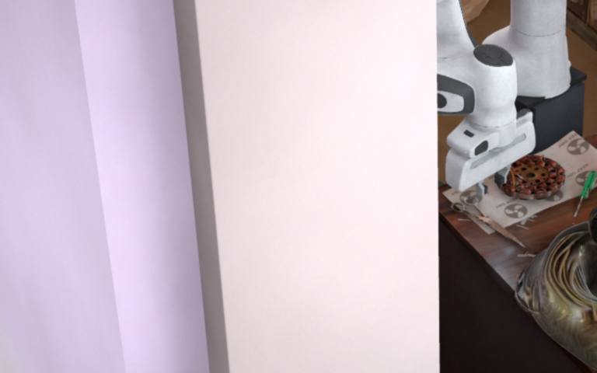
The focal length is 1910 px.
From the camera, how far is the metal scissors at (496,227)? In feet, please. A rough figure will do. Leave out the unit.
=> 12
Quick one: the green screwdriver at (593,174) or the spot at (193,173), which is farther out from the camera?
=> green screwdriver at (593,174)
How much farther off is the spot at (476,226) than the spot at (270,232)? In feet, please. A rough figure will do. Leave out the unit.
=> 4
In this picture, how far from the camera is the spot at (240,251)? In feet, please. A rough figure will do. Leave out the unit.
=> 7
